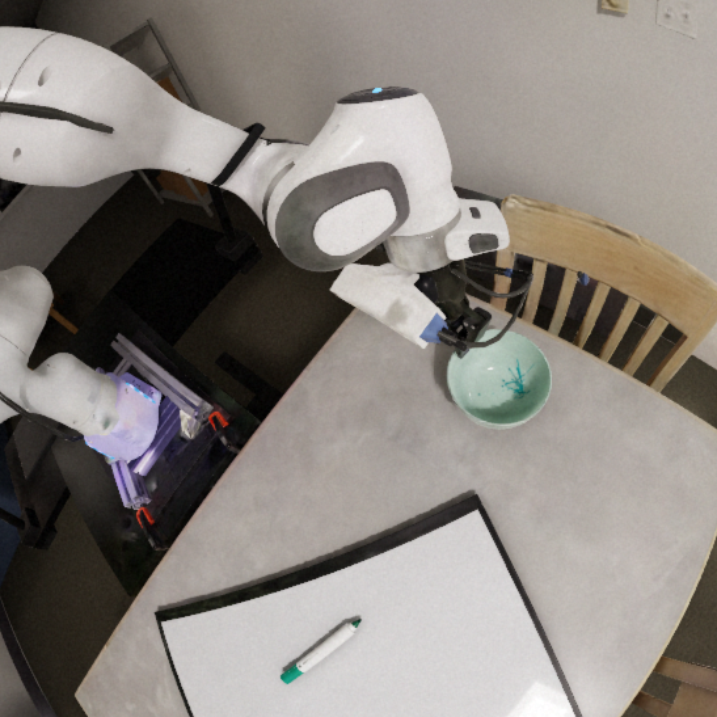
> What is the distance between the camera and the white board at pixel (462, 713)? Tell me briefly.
Approximately 315 mm.
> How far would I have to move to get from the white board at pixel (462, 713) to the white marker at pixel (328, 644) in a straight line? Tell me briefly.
Straight line: 211 mm.
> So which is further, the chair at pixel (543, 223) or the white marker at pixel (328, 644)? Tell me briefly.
The chair is further away.
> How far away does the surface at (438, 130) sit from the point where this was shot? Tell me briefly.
Roughly 267 mm.
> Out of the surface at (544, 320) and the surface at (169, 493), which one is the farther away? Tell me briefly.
The surface at (544, 320) is further.
